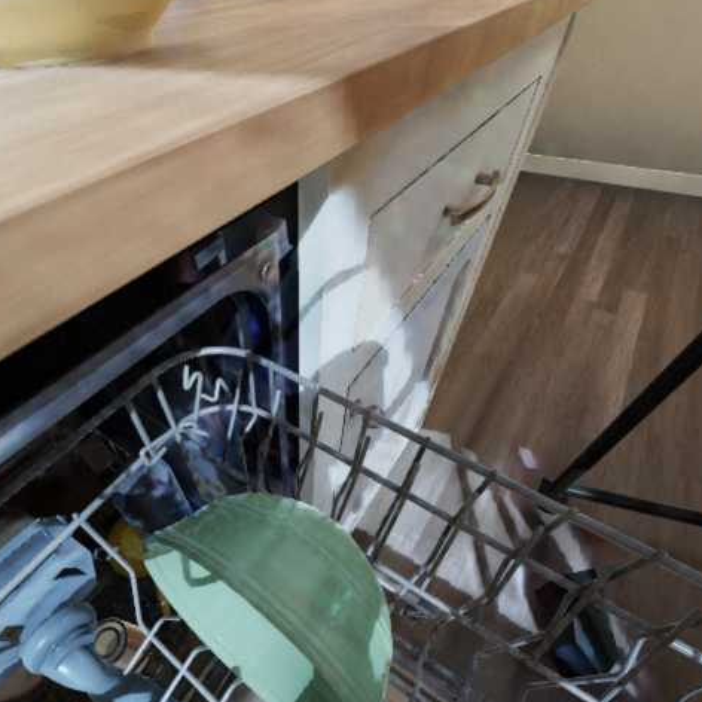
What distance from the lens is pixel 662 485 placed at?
3.778 ft

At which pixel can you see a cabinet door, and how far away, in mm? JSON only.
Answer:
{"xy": [403, 356], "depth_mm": 633}

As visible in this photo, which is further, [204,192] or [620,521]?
[620,521]

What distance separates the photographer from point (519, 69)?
498mm

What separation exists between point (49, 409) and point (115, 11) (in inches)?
8.02

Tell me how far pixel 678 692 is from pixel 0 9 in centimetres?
126.9

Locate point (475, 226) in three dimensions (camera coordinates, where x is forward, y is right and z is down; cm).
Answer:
(64.3, 15.5, -15.9)

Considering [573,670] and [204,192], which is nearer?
[204,192]

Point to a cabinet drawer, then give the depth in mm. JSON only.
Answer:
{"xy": [429, 217], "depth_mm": 413}

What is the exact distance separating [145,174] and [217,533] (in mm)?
140

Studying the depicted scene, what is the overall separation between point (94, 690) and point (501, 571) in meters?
0.248

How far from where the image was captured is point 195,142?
0.110 meters

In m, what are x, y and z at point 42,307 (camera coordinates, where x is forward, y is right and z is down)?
(0.079, -0.074, -0.010)

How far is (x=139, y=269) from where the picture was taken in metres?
0.102

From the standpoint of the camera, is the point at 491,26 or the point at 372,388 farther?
the point at 372,388

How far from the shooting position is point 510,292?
72.03 inches

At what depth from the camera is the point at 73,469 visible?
487 millimetres

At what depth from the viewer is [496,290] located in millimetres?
1832

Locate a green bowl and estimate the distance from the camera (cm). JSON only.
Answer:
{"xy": [308, 595], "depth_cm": 14.0}

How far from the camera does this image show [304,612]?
133 mm
